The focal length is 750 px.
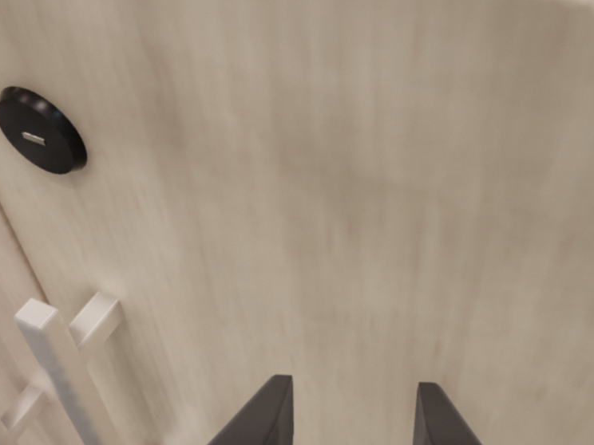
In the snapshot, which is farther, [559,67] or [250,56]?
[250,56]

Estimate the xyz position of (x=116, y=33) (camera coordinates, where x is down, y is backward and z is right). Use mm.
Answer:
(-32, -129, -31)

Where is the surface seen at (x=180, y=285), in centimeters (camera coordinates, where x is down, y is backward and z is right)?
(1.5, -18.3, -2.8)

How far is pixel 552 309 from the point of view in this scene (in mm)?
124

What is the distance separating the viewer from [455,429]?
0.305ft

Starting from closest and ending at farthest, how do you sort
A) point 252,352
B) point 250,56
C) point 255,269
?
point 250,56 < point 255,269 < point 252,352

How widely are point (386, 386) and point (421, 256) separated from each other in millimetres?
49

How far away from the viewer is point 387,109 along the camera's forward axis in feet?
0.363

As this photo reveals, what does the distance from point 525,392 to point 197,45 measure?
0.294 feet

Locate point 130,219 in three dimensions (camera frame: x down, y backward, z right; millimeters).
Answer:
(-1, -172, -38)

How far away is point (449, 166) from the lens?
0.113 m

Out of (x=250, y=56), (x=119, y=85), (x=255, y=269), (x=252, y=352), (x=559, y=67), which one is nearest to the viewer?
(x=559, y=67)

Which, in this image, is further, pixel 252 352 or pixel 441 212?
pixel 252 352

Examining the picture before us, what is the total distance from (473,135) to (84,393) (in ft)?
0.463

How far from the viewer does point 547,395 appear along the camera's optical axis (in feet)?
0.466

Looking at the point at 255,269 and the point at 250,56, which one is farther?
the point at 255,269

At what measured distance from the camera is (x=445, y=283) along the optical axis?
0.436ft

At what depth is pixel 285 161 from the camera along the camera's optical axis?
13.1 cm

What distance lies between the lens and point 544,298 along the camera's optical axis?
4.84 inches

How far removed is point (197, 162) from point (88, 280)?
0.078m

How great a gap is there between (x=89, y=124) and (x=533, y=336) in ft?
0.312

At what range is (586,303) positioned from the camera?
119 mm
